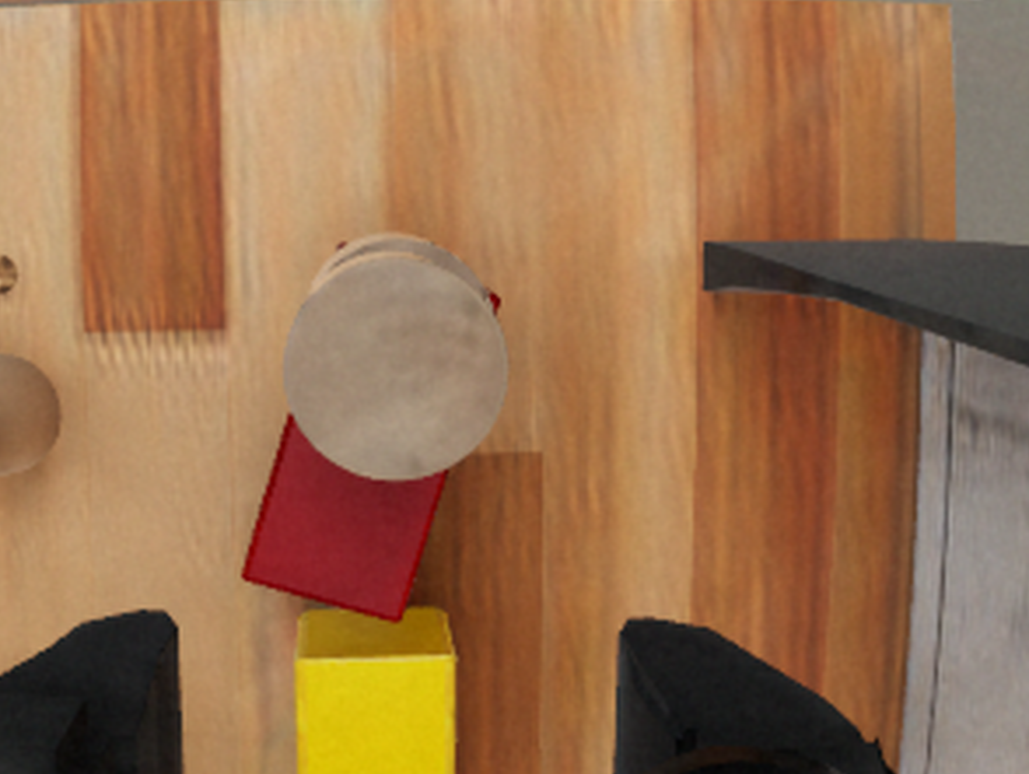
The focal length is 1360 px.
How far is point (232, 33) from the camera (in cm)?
25.9
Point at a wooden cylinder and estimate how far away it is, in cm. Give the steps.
Pixel: (404, 334)
Endpoints: (395, 253), (395, 478)
Span in the image = 478 − 253 = 225 px
True span ≈ 2.9 cm
Depth = focal length × true span ÷ span in the image = 1360 × 2.9 ÷ 225 = 17.5 cm
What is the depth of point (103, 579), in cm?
26.2
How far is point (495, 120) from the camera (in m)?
0.260
